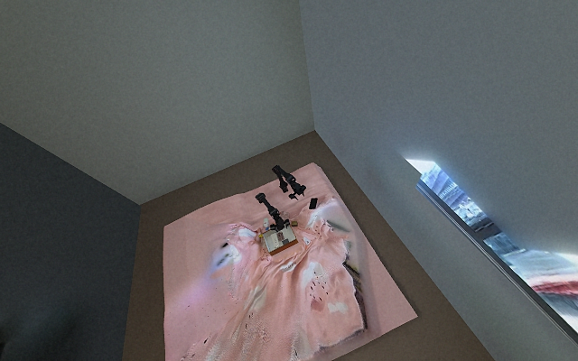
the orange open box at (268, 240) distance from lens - 6.6 ft.
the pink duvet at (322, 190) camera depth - 7.1 ft.
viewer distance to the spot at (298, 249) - 6.2 ft.
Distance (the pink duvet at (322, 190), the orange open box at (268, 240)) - 2.6 ft.
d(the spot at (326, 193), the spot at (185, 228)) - 5.3 ft.
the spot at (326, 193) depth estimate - 7.0 ft.
